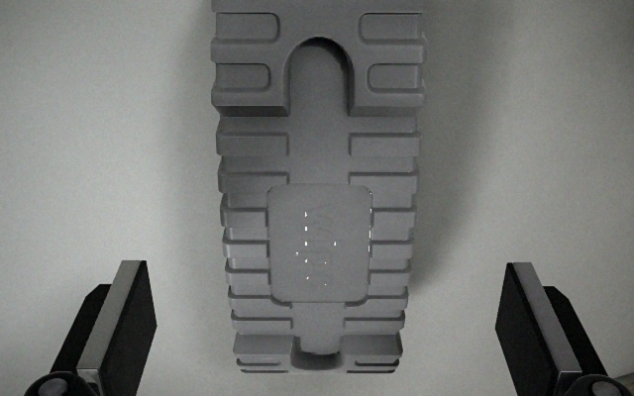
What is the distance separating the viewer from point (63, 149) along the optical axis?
0.223m

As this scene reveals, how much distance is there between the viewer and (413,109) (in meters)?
0.163

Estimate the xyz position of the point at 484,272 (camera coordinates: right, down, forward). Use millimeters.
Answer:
(64, 29, 250)

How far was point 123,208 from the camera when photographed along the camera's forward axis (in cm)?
23.5

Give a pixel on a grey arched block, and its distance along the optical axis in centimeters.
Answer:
(327, 64), 16.6 centimeters

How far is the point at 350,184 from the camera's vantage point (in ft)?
0.569

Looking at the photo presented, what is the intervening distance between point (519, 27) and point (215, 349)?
6.70 inches

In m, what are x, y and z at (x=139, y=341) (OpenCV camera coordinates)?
(-0.042, 0.034, 0.155)

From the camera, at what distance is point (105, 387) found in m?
0.134

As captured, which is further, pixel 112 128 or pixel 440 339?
pixel 440 339

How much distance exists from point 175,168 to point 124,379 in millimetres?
97

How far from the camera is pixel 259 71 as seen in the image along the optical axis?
0.531 feet

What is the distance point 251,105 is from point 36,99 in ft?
0.301

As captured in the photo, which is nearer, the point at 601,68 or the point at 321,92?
the point at 321,92

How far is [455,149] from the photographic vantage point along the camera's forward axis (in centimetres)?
22.3

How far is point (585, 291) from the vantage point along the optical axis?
255 millimetres

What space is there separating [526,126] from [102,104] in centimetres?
14.0

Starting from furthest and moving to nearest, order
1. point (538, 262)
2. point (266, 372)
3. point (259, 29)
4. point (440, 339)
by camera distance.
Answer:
point (440, 339) → point (538, 262) → point (266, 372) → point (259, 29)
